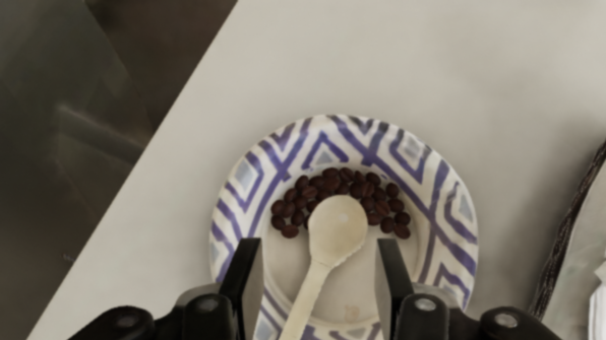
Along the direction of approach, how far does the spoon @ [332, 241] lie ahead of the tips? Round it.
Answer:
11 cm
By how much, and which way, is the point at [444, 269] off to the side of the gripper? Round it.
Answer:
right 7 cm
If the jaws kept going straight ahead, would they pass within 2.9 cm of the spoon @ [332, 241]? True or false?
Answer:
false
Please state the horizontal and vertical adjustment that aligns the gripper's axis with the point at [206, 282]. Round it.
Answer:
left 7 cm; down 7 cm
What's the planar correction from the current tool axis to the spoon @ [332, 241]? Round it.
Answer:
right 1 cm; down 5 cm
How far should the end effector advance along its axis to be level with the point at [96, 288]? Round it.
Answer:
10 cm
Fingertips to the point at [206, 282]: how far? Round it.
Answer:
15 cm
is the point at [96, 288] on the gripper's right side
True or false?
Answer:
false
